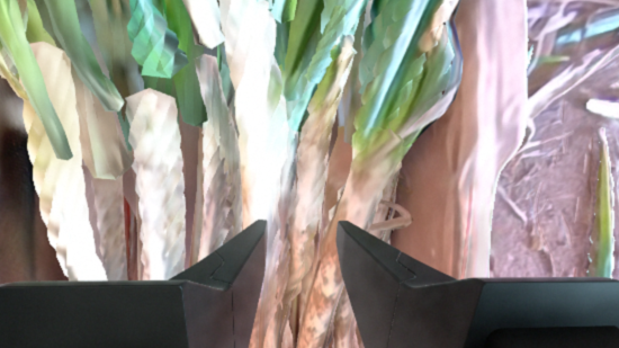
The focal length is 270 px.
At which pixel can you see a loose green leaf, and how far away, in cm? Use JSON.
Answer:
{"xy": [601, 232], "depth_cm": 39.8}

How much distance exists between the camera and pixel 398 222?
151 mm

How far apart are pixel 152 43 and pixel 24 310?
4.70 inches

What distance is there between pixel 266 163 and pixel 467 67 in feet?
0.350

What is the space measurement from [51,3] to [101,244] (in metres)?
0.129

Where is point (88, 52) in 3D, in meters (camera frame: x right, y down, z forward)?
(-0.097, -0.053, 0.119)

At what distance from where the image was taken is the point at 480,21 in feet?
0.417

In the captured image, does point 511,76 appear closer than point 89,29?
Yes

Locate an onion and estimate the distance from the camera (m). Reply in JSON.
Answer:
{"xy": [310, 107], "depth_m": 0.146}

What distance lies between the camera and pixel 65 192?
0.435ft

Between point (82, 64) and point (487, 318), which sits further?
point (82, 64)

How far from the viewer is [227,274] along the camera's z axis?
6.3 centimetres

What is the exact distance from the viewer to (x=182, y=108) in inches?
6.27

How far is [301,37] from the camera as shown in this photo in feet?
0.458

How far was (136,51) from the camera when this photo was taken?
0.405 feet

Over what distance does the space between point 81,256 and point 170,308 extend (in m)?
0.148

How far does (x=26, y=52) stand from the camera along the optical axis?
10.2 cm

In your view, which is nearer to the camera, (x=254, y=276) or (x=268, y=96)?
(x=254, y=276)

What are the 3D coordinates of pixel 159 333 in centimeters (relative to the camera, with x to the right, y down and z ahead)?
(-2.2, 2.3, 3.8)
